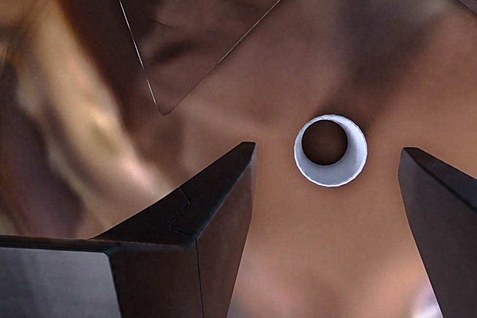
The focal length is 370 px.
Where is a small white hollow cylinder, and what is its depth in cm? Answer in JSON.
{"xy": [338, 176], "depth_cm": 11.7}
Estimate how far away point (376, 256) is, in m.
0.131
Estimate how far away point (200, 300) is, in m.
0.064
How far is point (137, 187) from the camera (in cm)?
13.2
